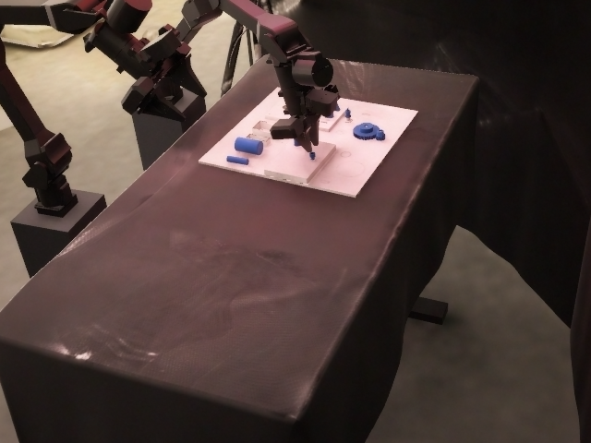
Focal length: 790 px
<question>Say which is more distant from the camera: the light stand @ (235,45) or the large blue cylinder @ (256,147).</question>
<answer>light stand</answer>
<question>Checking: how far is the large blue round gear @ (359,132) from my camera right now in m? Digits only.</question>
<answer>1.80</answer>
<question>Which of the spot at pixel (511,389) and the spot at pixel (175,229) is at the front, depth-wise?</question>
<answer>spot at pixel (175,229)</answer>
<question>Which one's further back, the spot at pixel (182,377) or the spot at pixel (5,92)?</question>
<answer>spot at pixel (5,92)</answer>
